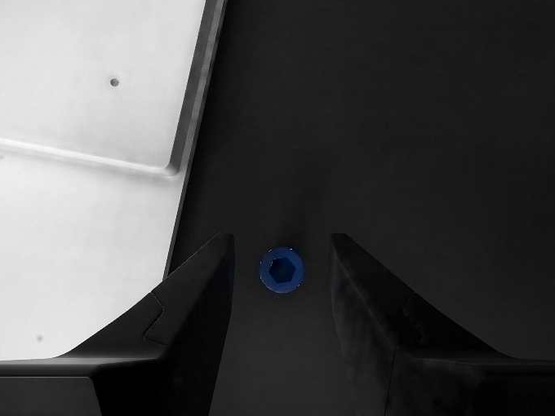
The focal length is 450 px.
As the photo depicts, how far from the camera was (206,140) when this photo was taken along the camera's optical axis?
0.524 feet

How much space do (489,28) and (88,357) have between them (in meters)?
0.17

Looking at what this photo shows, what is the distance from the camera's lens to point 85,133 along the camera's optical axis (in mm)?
140

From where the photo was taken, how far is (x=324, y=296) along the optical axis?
153mm

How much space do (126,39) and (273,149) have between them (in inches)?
2.36

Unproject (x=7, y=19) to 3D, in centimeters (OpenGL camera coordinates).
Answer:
(-8.7, 6.1, -14.4)

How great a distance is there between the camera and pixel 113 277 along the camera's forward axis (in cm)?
14.8

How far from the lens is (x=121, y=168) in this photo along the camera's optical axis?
0.498 ft

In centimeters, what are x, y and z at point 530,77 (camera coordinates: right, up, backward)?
(9.2, 4.7, -16.1)

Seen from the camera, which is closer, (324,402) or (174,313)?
(174,313)

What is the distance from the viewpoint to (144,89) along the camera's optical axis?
0.463 feet

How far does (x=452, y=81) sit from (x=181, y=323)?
0.13 m

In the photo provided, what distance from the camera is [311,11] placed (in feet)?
0.54

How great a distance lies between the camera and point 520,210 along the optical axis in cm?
15.6

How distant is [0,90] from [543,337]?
19.4 centimetres

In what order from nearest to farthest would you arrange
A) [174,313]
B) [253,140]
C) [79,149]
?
[174,313], [79,149], [253,140]

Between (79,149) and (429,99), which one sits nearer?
(79,149)

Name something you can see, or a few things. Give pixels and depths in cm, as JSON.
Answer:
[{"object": "blue hex socket cylinder", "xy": [286, 266], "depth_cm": 13.1}]
